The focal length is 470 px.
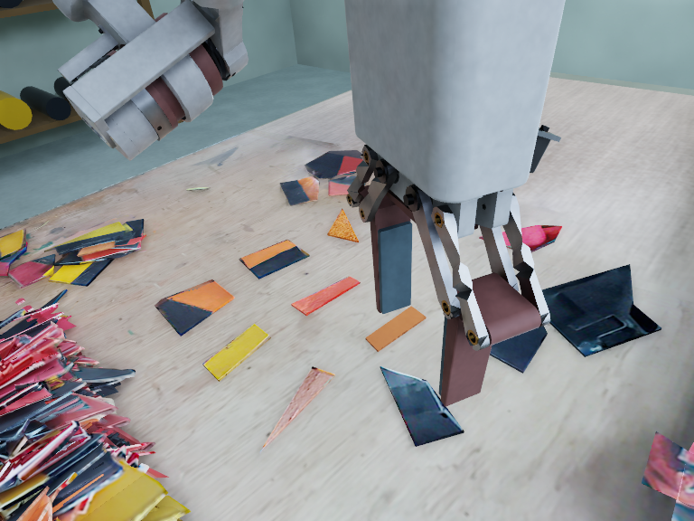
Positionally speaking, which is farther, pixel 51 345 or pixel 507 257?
pixel 51 345

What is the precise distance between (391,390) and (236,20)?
11.30 inches

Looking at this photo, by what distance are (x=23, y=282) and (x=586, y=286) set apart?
0.509 metres

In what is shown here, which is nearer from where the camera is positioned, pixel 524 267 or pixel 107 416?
pixel 524 267

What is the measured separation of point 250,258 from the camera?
453 millimetres

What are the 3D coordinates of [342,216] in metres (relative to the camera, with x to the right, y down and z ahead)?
(-0.005, -0.047, 0.503)

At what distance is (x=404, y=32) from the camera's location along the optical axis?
0.483 feet

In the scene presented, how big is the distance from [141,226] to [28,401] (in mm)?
263

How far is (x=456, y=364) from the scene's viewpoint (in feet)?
0.687

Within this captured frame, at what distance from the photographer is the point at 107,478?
23.7 cm

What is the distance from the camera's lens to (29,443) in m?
0.246

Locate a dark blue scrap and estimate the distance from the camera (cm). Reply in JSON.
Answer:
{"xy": [426, 405], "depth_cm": 30.2}

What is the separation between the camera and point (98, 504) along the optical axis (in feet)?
0.743

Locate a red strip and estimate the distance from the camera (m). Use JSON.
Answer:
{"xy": [322, 295], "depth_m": 0.400}

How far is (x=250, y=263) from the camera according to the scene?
445 mm

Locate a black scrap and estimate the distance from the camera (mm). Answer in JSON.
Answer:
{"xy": [589, 328], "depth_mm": 346}

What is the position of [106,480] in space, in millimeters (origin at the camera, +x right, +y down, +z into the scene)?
(-121, 111, 236)

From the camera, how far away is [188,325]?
38.2cm

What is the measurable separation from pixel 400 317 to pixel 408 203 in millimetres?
199

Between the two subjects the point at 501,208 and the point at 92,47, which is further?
the point at 92,47
